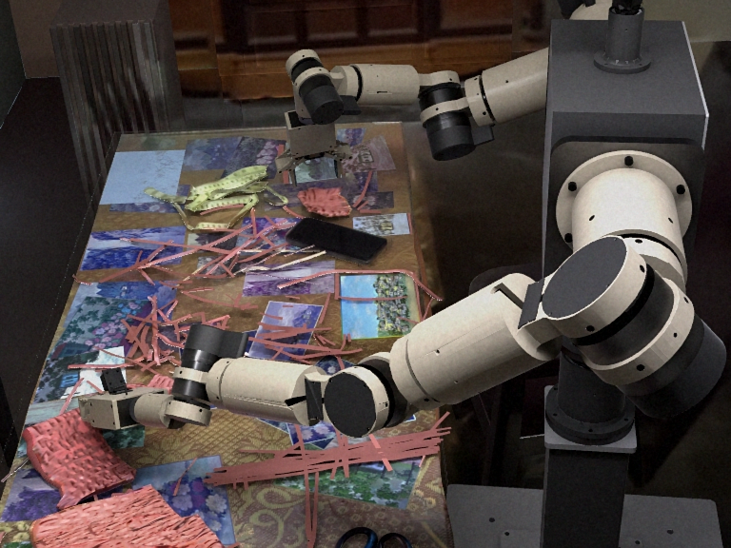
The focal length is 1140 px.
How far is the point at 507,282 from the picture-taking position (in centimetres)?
116.6

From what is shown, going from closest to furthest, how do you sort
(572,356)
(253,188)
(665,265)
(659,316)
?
(659,316) < (665,265) < (572,356) < (253,188)

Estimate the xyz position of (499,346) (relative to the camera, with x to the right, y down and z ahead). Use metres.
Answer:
(0.134, 0.073, 1.145)

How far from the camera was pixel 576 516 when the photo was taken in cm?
179.7

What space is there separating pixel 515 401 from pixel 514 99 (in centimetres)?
79.1

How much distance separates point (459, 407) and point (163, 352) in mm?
1138

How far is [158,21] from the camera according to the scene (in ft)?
9.201

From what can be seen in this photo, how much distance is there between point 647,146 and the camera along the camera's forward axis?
4.232ft

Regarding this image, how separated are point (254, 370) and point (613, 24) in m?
0.603

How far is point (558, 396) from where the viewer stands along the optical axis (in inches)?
68.18

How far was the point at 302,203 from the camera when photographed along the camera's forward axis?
2.172 meters

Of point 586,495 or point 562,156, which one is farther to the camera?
point 586,495

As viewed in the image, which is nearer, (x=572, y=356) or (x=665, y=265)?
(x=665, y=265)

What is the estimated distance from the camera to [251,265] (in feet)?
6.604

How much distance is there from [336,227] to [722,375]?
1305 mm

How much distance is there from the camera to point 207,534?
4.731ft

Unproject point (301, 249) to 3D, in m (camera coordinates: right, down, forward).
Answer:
(-0.113, -0.043, 2.010)
